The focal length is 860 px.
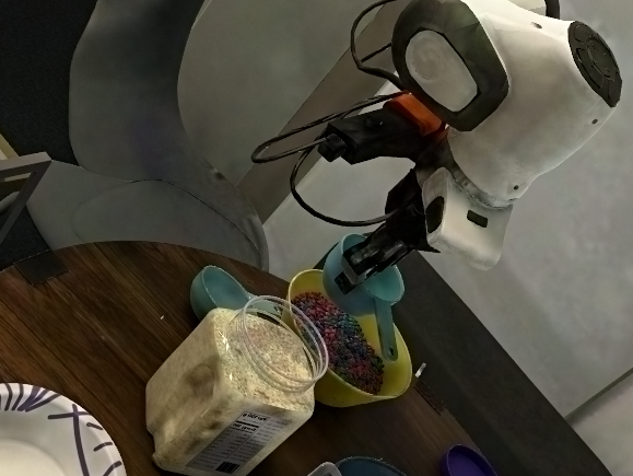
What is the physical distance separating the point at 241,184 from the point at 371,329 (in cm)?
165.9

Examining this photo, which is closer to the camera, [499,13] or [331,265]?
[499,13]

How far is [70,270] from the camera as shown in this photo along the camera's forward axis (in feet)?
2.722

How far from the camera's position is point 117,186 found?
2060 millimetres

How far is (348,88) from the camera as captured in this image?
2.399 meters

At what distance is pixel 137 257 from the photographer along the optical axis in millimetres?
907

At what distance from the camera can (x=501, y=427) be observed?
6.103ft

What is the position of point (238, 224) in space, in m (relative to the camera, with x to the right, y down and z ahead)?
(-0.207, -0.034, 2.288)

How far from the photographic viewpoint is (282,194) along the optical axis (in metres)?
2.559

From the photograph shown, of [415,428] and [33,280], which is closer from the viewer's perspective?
[33,280]

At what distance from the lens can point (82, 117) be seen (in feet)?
6.876

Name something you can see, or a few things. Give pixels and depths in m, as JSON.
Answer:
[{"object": "teal scoop", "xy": [368, 299], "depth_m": 0.894}, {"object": "white patterned paper bowl", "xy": [4, 475], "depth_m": 0.633}]

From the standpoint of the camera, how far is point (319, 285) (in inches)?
39.38

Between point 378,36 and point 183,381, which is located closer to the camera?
point 183,381

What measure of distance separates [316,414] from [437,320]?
109.2 cm

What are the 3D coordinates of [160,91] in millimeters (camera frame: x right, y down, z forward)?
(-423, -395, 2344)

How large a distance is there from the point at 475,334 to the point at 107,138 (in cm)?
101.2

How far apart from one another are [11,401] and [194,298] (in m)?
0.260
